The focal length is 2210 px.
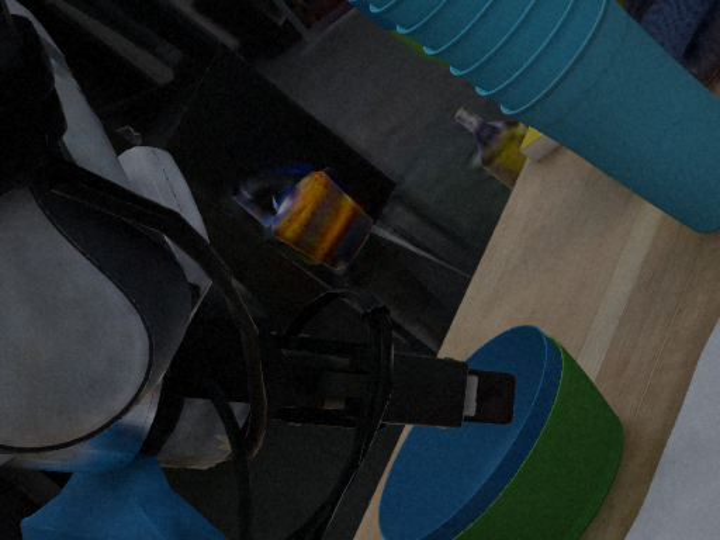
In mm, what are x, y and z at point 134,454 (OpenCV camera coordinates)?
(-85, 69, 829)

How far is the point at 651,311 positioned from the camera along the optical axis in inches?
41.76

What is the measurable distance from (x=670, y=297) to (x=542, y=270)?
0.169 metres

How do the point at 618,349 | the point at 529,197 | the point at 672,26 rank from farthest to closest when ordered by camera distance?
the point at 529,197 > the point at 672,26 > the point at 618,349

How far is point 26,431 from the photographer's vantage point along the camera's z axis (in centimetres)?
67.7

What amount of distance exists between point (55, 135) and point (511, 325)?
598mm

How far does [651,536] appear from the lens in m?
0.896

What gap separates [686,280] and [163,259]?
427mm

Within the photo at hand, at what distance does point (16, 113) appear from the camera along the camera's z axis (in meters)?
0.619

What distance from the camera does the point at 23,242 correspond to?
64.4 cm

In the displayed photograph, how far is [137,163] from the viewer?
810 mm

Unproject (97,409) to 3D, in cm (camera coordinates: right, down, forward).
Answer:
(-8.1, 4.3, 68.1)

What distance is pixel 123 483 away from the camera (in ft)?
2.745

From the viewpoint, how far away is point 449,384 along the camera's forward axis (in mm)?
875

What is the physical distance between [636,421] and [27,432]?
0.397m

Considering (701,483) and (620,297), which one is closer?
(701,483)

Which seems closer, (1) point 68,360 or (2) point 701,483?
(1) point 68,360
